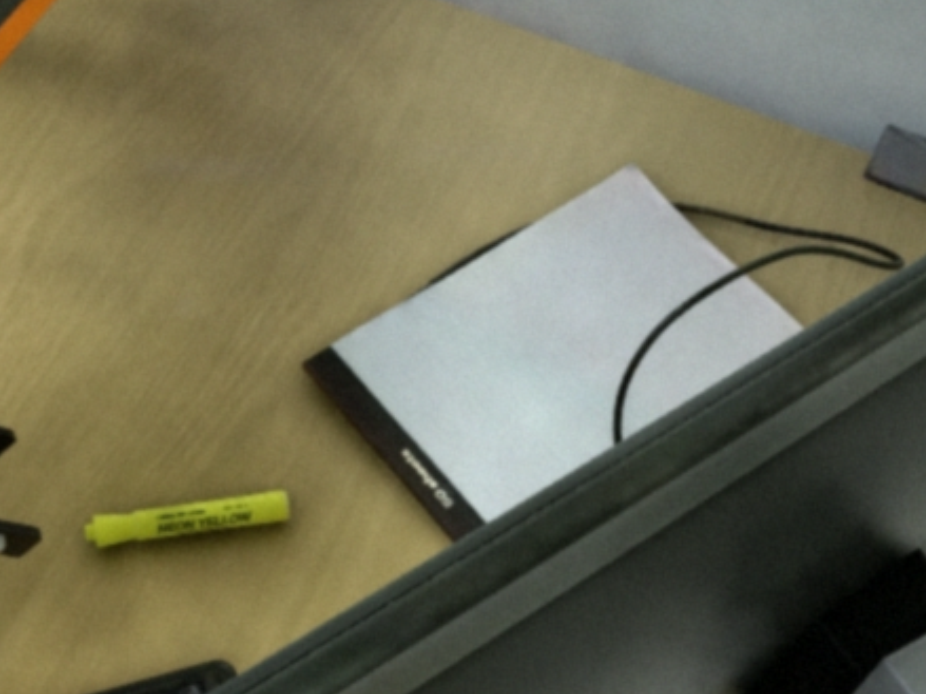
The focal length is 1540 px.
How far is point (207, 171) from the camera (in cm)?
108.2
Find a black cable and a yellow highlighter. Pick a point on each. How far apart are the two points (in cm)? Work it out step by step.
Black cable: pixel (874, 247), depth: about 99.8 cm
Yellow highlighter: pixel (220, 509), depth: about 91.5 cm
Offset across the image: about 44.9 cm
Depth offset = 99.8 - 91.5 = 8.3 cm
Distance = sqrt(offset across the image^2 + depth offset^2) = sqrt(44.9^2 + 8.3^2) = 45.7 cm
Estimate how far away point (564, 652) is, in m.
0.39
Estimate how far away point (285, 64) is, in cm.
114.3
